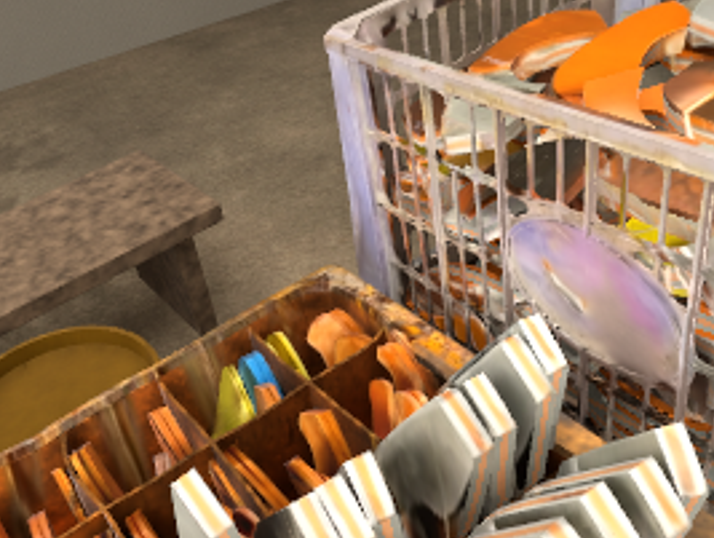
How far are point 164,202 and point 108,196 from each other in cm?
11.0

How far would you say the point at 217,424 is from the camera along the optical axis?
523mm

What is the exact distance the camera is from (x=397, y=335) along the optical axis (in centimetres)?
48.3

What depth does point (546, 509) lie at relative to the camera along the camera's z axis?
0.313 m

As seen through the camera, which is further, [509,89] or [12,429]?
[12,429]

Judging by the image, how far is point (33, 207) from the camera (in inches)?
48.11

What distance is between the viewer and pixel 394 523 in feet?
1.041

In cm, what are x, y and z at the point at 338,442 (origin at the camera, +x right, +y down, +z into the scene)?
(-1.2, 9.9, 44.6)

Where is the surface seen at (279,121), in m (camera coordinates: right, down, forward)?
(-0.192, -0.359, 1.880)

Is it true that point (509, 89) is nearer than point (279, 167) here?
Yes

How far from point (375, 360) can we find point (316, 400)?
0.169 ft

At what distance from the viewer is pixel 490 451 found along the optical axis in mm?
342

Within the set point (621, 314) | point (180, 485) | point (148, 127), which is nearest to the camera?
point (180, 485)

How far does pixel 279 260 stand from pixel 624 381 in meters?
0.969

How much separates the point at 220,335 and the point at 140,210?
73.0 centimetres

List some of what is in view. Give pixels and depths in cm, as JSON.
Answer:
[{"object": "white crate", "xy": [613, 319], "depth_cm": 46.3}]

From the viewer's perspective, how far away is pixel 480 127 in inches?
20.39

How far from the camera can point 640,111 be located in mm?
495
